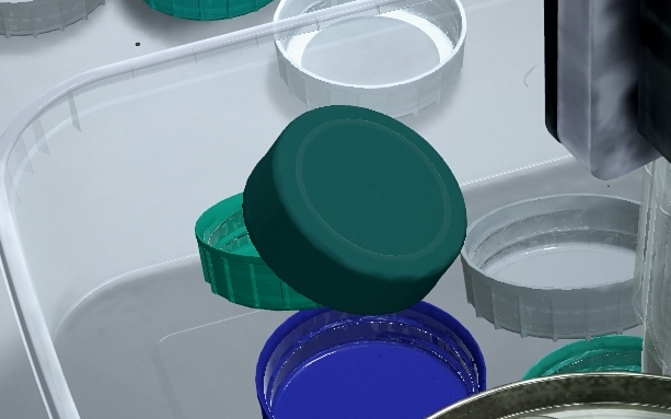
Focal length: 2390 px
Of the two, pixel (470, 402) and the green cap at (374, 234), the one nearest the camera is pixel (470, 402).
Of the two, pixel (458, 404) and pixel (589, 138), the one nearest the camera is pixel (589, 138).
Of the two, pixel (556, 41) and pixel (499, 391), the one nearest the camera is pixel (556, 41).
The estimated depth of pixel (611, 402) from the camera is 30.0cm.
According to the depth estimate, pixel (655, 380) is 29.8cm from the camera.
